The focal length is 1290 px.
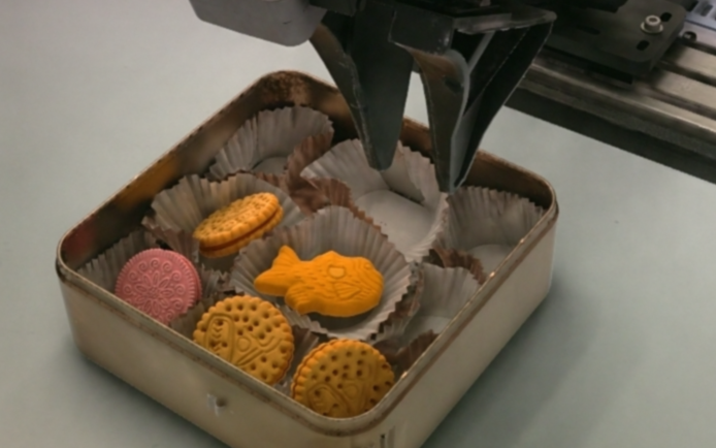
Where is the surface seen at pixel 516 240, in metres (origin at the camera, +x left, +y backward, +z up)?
(-0.083, -0.678, -0.008)

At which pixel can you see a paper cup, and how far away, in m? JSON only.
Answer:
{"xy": [303, 129], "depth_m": 0.724}

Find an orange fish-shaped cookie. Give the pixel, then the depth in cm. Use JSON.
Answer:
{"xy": [299, 282], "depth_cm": 63.6}

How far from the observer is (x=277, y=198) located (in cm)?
66.9

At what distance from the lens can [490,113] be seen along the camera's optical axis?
51.0cm

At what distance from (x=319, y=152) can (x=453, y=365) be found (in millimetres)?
176

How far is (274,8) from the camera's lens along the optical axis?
0.368 meters

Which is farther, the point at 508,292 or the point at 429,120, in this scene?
the point at 508,292

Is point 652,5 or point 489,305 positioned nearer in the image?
point 489,305

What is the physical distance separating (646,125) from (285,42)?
1.456 feet

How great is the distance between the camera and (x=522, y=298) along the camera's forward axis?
627 millimetres

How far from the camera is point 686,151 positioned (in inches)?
30.02

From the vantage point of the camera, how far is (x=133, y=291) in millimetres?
635

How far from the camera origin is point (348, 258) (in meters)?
0.651

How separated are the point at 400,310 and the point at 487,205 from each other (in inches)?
2.88

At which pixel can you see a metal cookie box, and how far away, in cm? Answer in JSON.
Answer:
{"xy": [527, 269], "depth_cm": 61.6}

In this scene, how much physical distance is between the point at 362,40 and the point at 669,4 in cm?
38.8

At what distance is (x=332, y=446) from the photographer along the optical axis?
1.767 feet

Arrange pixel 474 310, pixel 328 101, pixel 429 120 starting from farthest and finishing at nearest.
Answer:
pixel 328 101
pixel 474 310
pixel 429 120

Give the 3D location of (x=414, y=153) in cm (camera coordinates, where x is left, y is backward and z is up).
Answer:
(-3.0, -68.2, 3.7)
